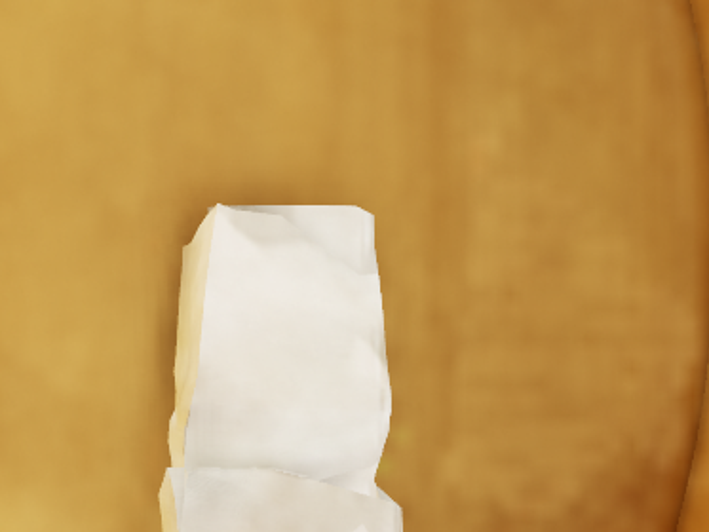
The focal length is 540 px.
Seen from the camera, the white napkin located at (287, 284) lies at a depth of 0.11 metres.
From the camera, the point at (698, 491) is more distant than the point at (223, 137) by 0.13 metres.
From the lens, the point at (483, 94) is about 0.19 metres away.
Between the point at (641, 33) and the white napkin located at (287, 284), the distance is 0.26 metres.
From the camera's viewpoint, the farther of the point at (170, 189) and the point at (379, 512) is the point at (170, 189).
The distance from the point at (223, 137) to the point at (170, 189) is 0.02 metres.
